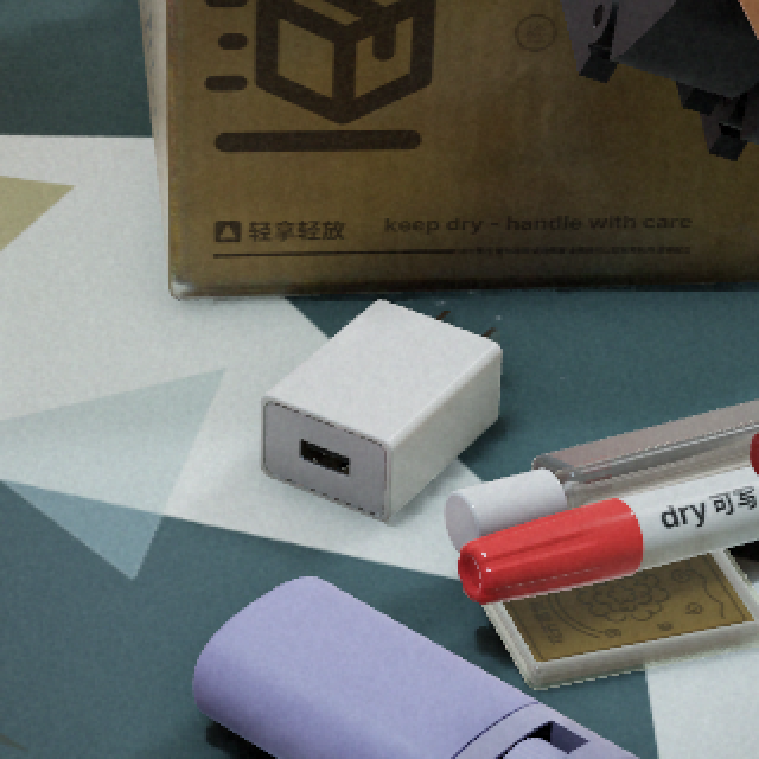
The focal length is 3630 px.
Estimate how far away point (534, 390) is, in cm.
84.8
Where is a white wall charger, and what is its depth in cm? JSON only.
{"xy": [430, 404], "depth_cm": 80.2}
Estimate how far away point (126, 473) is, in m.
0.811
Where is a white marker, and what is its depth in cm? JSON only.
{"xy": [708, 520], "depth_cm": 77.8}
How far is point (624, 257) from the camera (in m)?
0.880
